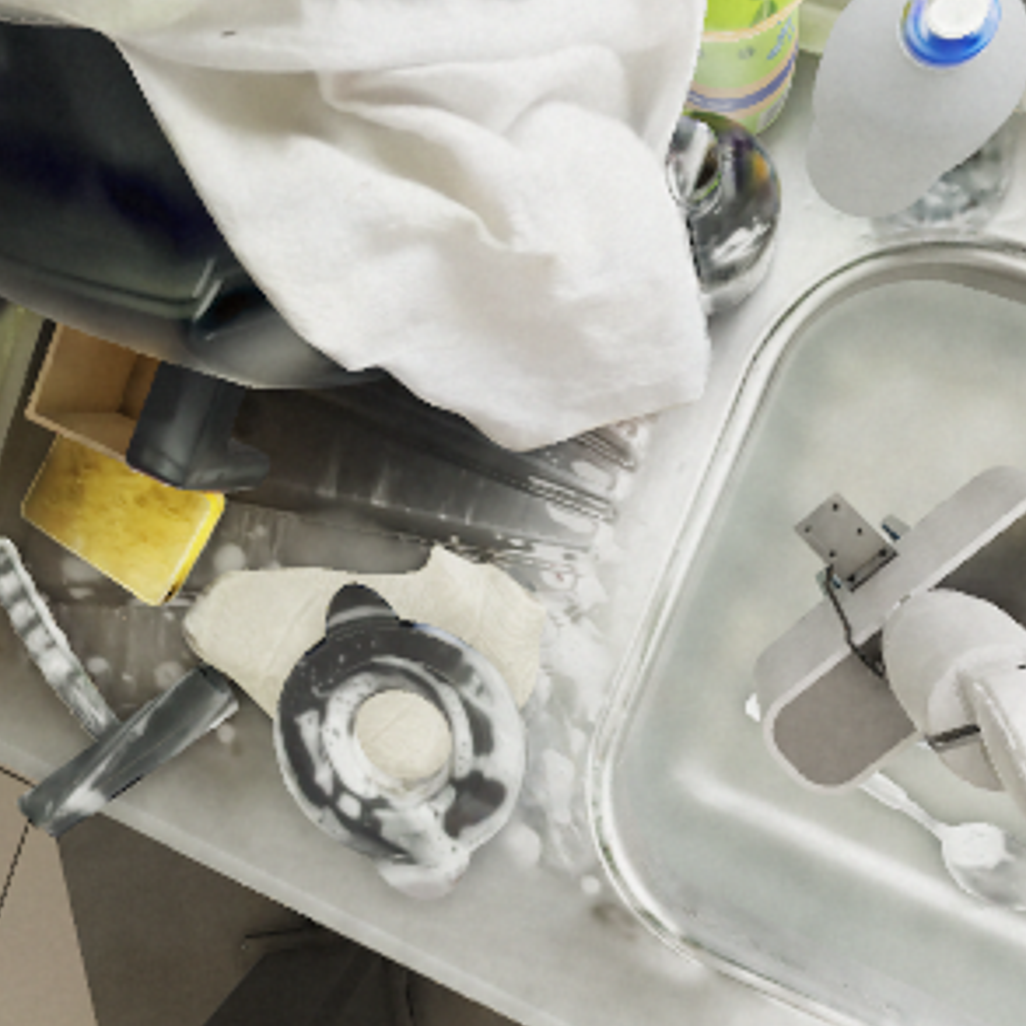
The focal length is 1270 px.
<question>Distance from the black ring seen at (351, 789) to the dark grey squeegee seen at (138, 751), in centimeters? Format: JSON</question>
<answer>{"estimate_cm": 12.6}</answer>
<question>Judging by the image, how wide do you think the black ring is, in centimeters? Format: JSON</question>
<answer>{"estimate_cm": 13.4}</answer>
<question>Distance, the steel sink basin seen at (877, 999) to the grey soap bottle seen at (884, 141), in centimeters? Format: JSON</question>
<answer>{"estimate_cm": 43.1}</answer>
